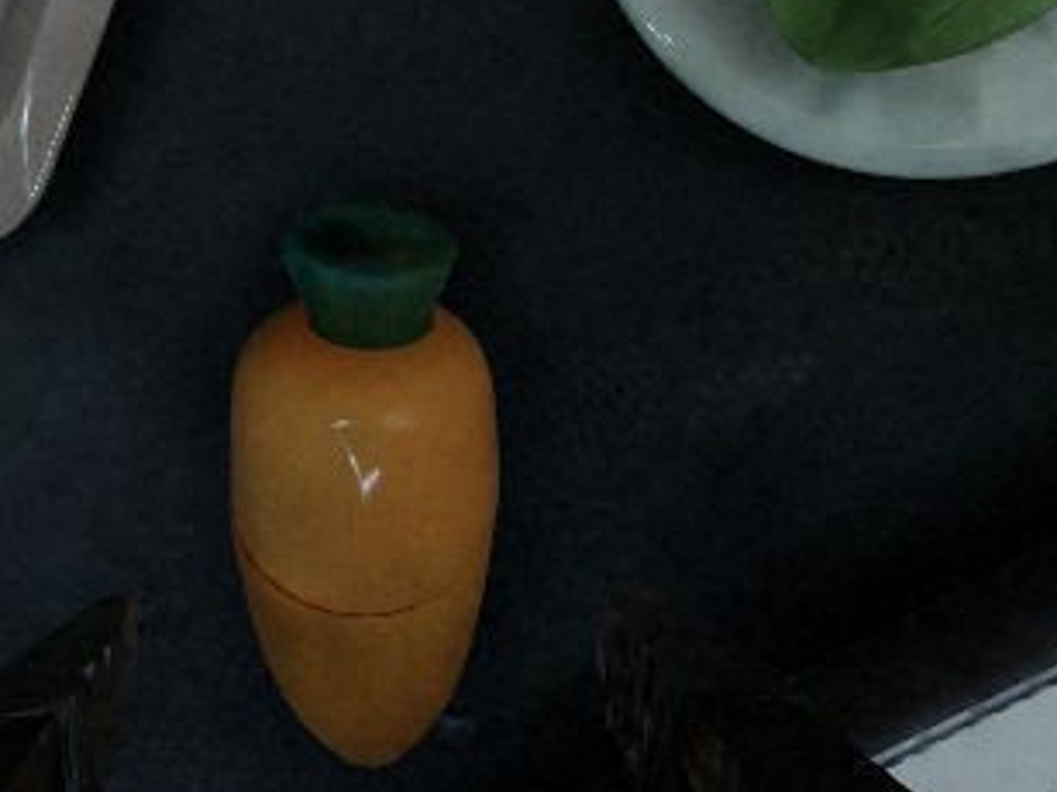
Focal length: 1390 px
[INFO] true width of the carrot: 34 mm.
